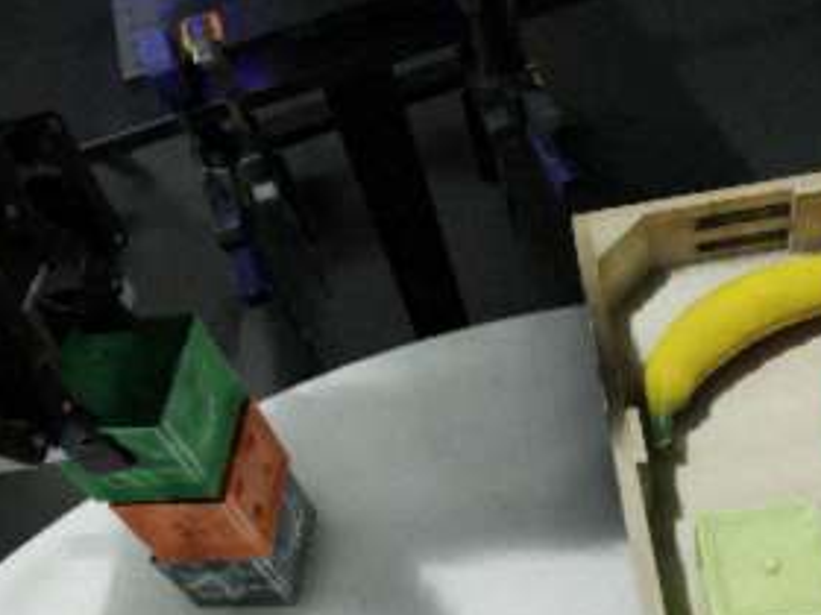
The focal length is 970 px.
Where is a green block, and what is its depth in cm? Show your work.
Location: (174, 408)
Edge pixels: (143, 316), (153, 500)
Size in the image = √((153 − 143)² + (500 − 316)²) = 184 px
Real size ≈ 7.5 cm
Distance = focal length × real size ÷ size in the image = 970 × 7.5 ÷ 184 = 39.5 cm
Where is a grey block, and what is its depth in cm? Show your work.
Location: (277, 581)
Edge pixels: (190, 601), (316, 522)
Size in the image = √((316 − 190)² + (601 − 522)²) = 149 px
Real size ≈ 7.2 cm
Distance = focal length × real size ÷ size in the image = 970 × 7.2 ÷ 149 = 46.9 cm
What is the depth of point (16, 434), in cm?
31.5
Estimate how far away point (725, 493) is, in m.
0.48
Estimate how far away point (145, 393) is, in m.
0.36
